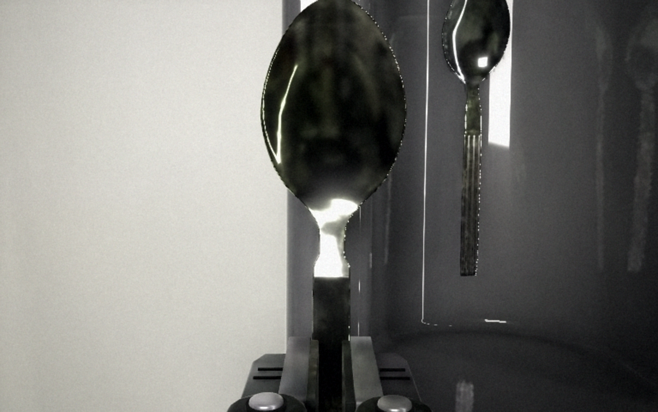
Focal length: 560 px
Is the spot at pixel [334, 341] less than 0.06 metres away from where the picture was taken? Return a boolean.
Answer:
false
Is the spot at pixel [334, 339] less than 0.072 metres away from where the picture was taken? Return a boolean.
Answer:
false
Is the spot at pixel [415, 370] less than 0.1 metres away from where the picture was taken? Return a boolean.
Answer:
false
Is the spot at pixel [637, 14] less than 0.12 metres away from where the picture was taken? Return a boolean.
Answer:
false
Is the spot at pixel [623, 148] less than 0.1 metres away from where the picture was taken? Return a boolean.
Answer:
false
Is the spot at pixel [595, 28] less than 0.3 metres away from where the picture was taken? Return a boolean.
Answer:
true
